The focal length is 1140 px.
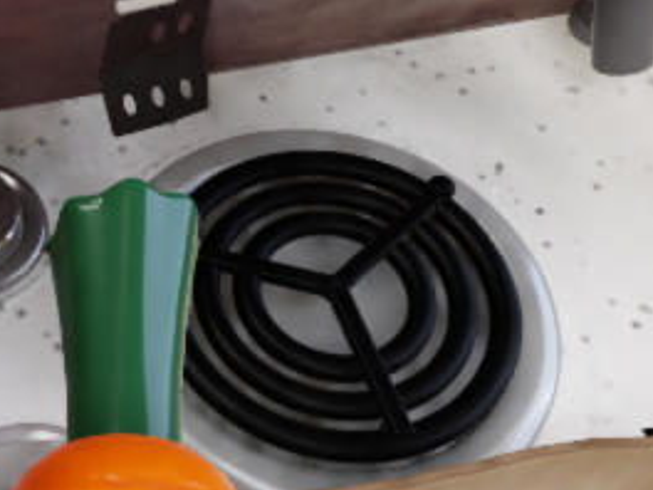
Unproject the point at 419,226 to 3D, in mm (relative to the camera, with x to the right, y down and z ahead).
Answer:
(27, -6, 361)

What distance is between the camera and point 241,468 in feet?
1.014

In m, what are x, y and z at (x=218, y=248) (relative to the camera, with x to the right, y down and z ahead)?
(-0.032, 0.001, 0.340)

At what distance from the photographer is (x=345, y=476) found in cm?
31.5

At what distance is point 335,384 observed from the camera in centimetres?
33.6

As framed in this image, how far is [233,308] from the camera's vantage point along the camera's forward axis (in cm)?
34.4

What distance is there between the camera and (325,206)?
0.374 metres

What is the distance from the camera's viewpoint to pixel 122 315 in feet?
0.430

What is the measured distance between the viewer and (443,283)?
1.161 ft

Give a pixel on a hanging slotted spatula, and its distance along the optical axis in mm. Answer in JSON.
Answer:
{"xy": [176, 53], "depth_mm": 319}

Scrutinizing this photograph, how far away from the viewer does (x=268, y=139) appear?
1.248 ft
